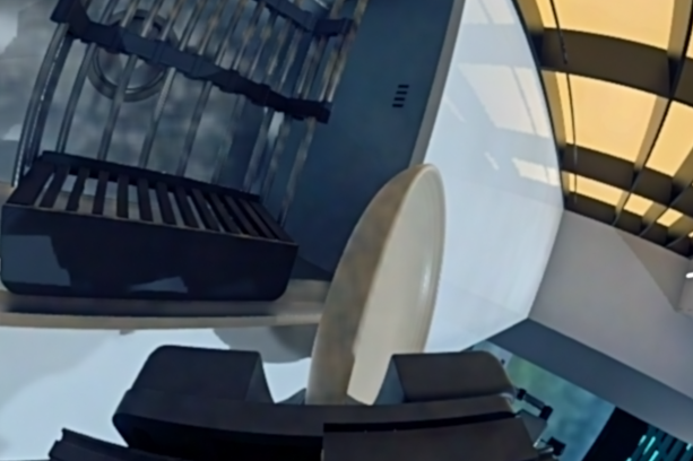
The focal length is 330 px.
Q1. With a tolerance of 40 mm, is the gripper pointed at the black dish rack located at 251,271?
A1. no

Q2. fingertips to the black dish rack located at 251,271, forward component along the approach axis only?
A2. about 0.10 m

